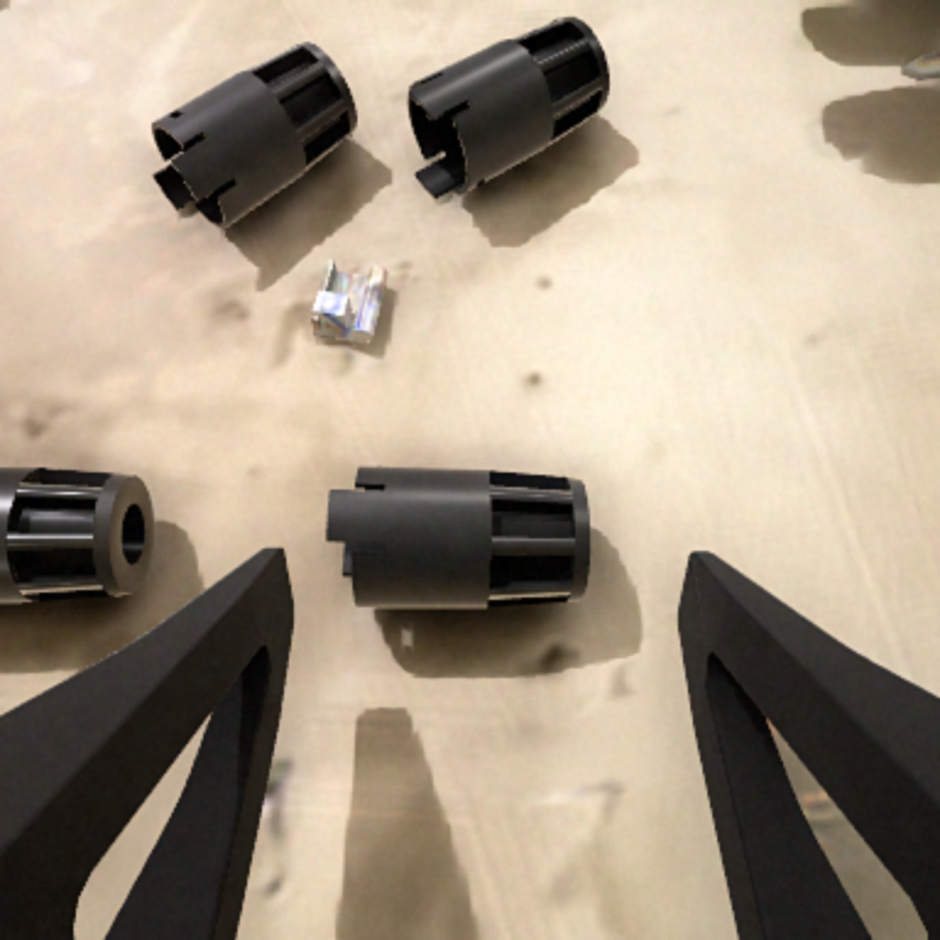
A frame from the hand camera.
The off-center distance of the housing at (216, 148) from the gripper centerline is 5 cm to the left.
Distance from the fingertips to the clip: 7 cm.
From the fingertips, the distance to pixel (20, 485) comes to 8 cm.
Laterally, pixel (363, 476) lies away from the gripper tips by 2 cm to the left.
